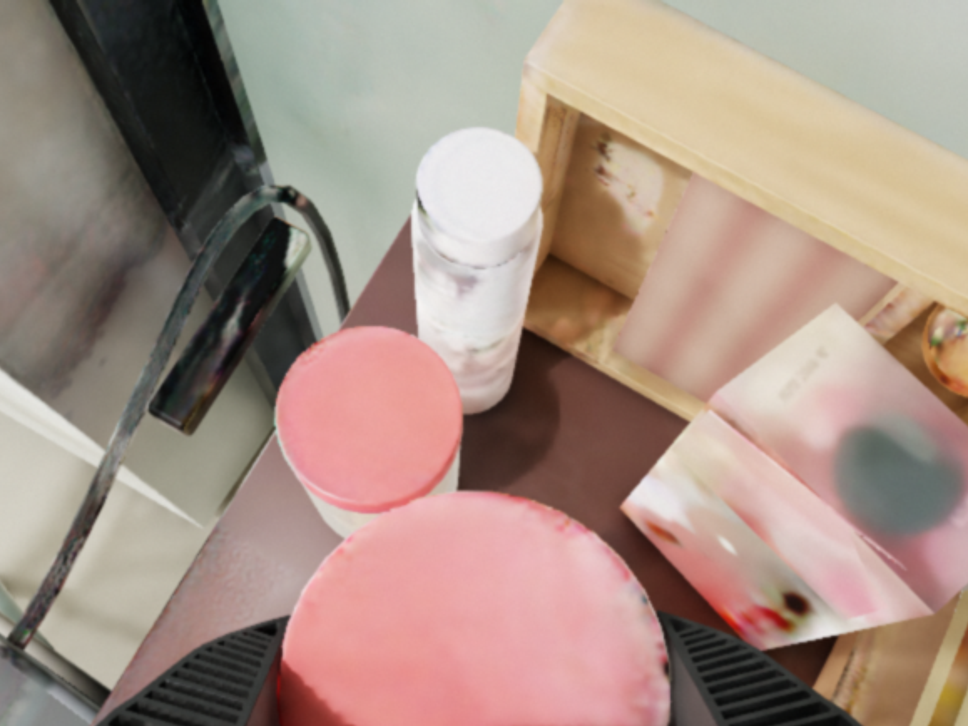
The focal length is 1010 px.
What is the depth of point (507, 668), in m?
0.18
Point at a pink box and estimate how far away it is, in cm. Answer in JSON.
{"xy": [791, 526], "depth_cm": 33.0}
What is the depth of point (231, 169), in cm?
76.0
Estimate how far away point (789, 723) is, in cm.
15.8
